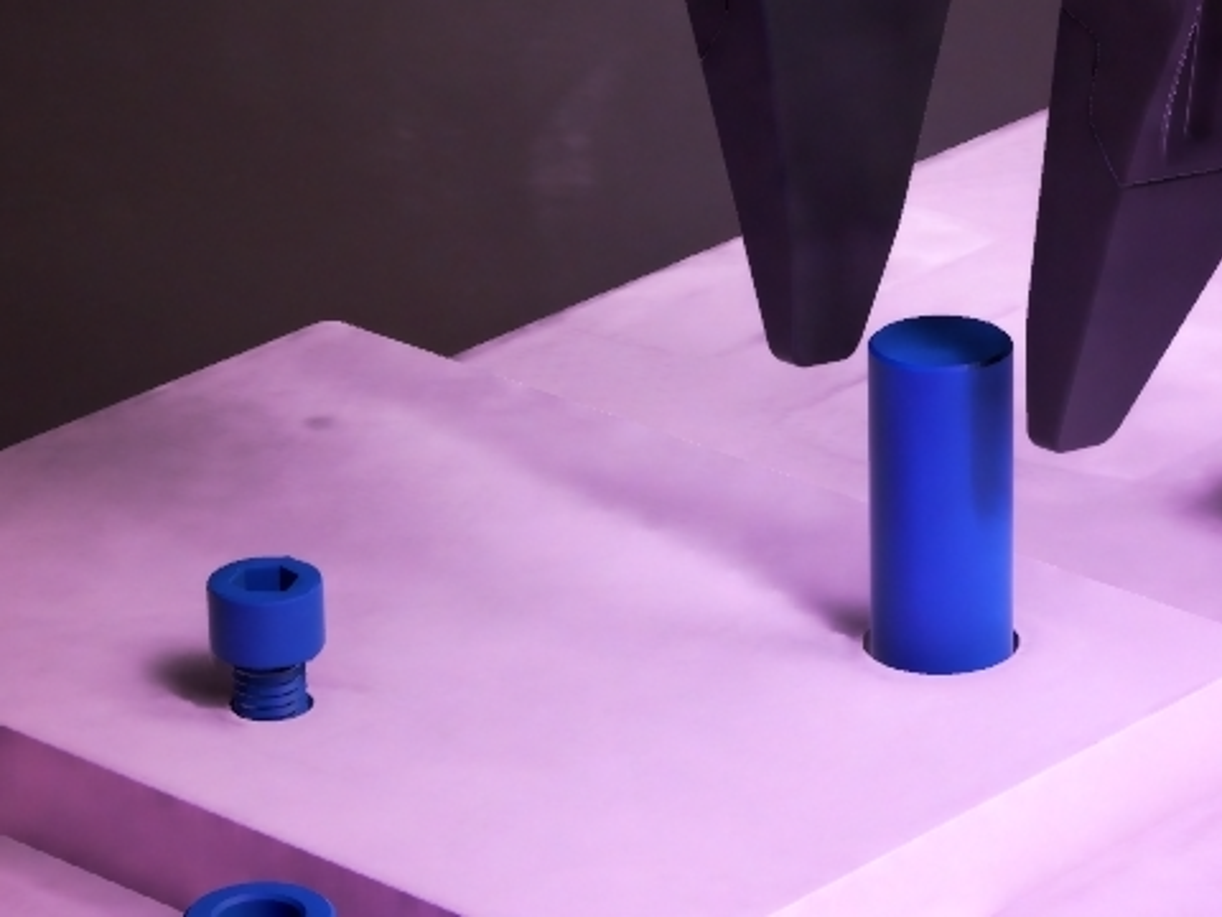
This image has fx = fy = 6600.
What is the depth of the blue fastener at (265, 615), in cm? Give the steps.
Actual span: about 1.8 cm
Opposite edges: (262, 557), (273, 720)
Span in the image = sqrt((273 - 262)^2 + (720 - 557)^2) = 163 px
Depth = focal length * actual span / span in the image = 6600 * 1.8 / 163 = 72.9 cm
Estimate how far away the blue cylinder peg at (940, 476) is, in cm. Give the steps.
Actual span: about 3.9 cm
Opposite edges: (940, 315), (940, 675)
Span in the image = 675 - 315 = 360 px
Depth = focal length * actual span / span in the image = 6600 * 3.9 / 360 = 71.5 cm
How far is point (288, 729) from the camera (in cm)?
71.1
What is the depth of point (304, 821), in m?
0.69
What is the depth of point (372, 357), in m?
0.81
